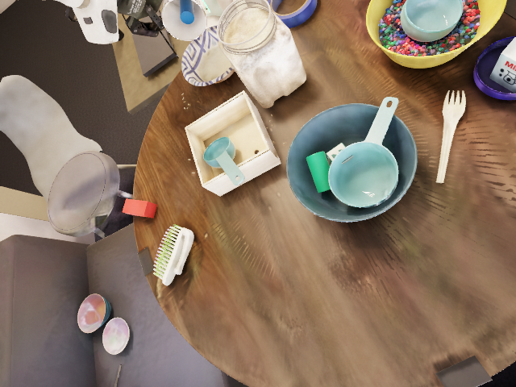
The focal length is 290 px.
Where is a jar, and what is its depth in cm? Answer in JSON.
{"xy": [264, 62], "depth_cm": 45.7}
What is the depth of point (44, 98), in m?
1.779
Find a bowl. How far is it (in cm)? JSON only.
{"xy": [91, 307], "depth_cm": 146.8}
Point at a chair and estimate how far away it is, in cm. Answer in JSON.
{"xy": [71, 207], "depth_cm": 164.5}
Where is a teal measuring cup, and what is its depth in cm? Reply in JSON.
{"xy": [370, 183], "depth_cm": 43.9}
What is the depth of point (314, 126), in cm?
45.0
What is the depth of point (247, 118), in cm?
56.3
